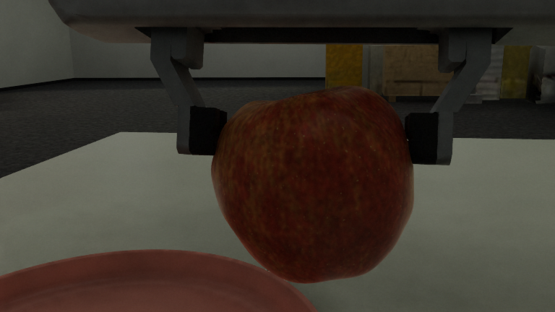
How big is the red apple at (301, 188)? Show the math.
True span ≈ 6.8 cm
Endpoints: (218, 203), (413, 170)
Span in the image = sqrt((413 - 218)^2 + (203 - 170)^2) = 198 px
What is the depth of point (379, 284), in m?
0.295
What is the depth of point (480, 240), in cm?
35.6
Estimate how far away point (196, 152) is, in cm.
18.3
